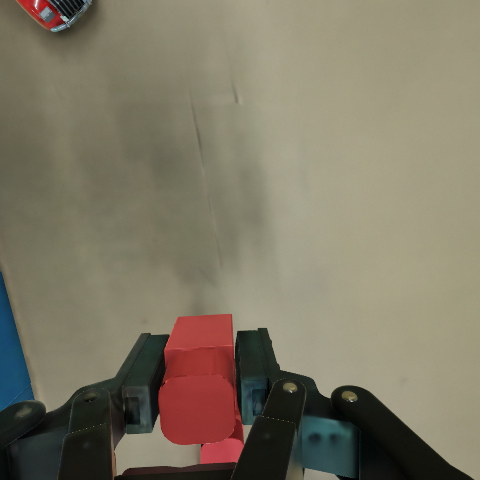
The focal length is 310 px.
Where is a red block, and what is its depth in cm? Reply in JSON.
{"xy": [200, 385], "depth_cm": 11.8}
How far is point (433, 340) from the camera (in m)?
0.266
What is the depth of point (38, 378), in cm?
25.5
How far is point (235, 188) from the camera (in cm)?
24.2
